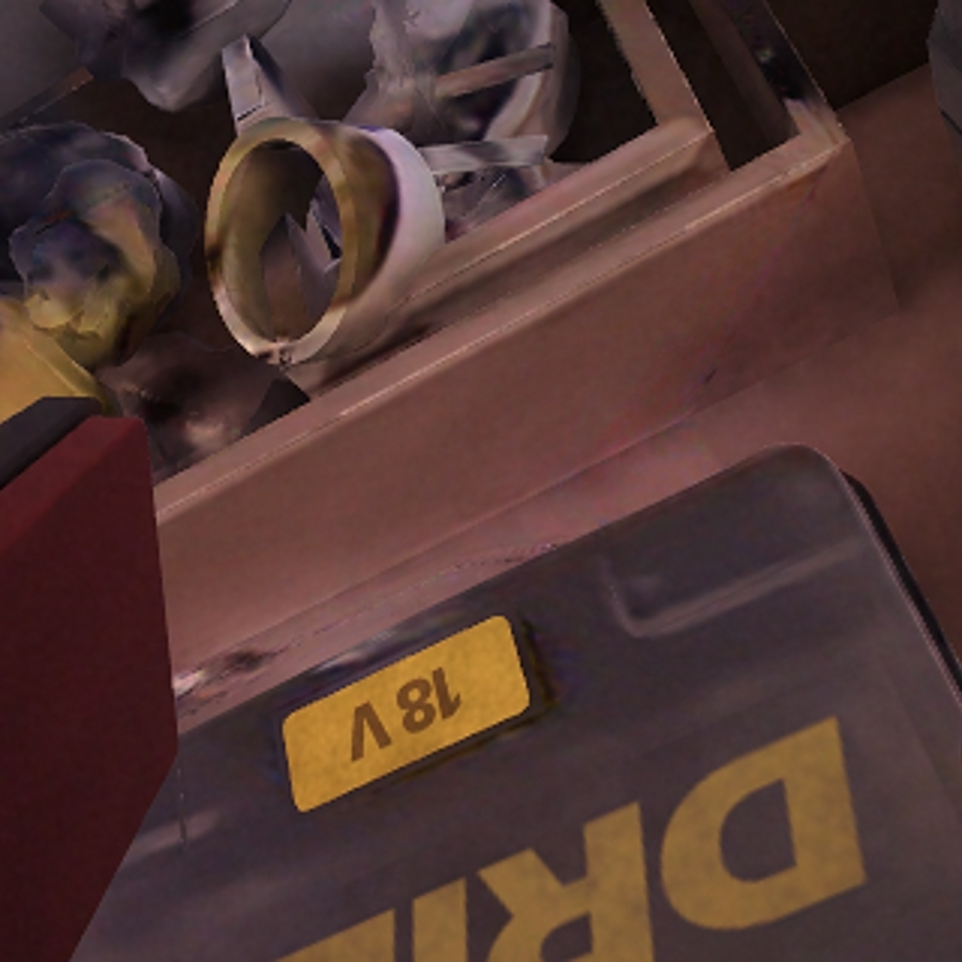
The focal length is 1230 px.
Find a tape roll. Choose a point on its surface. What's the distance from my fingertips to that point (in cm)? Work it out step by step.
Where the fingertips would meet: pixel (577, 597), depth ~ 7.7 cm
Tape roll: pixel (371, 266), depth ~ 44.2 cm
Ahead = object depth - fingertip depth = 44.2 - 7.7 = 36.5 cm
Right of the fingertips ~ -7.3 cm
Down from the fingertips ~ -8.5 cm
Straight-line distance = sqrt(ahead**2 + right**2 + down**2) = sqrt(36.5**2 + (-7.3)**2 + (-8.5)**2) = 38.2 cm
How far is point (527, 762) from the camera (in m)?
0.369
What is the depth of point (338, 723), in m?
0.400
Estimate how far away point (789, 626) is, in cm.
35.7
